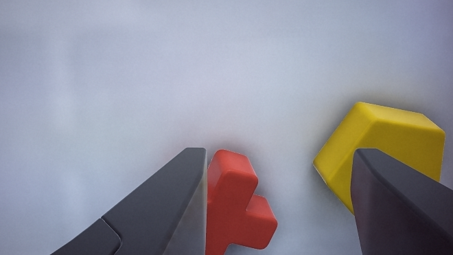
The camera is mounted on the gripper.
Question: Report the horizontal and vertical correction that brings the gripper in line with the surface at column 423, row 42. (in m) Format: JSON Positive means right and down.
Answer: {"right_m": 0.044, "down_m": -0.010}

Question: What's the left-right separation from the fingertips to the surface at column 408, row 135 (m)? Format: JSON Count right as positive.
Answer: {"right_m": 0.039}

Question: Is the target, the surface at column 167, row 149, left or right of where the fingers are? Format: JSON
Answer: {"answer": "left"}

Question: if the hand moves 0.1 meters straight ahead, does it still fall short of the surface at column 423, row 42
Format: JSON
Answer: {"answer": false}

